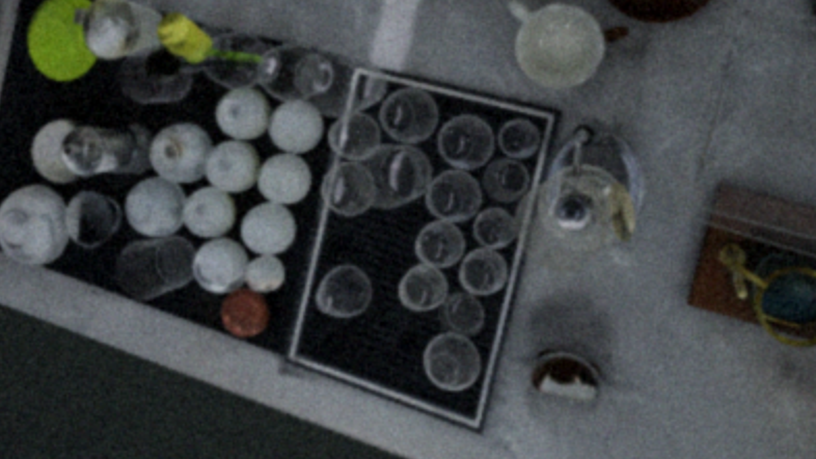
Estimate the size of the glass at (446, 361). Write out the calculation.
Actual size: about 7.5 cm
Opposite edges: (423, 361), (479, 361)
Size in pixels = 479 - 423 = 56 px
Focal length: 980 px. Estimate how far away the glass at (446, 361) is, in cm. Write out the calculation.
Depth = focal length * actual size / size in pixels = 980 * 7.5 / 56 = 131.2 cm
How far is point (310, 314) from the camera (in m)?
1.430
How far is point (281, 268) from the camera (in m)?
1.440
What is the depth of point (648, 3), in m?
1.254
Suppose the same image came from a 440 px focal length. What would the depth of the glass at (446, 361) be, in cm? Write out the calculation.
Depth = focal length * actual size / size in pixels = 440 * 7.5 / 56 = 58.9 cm
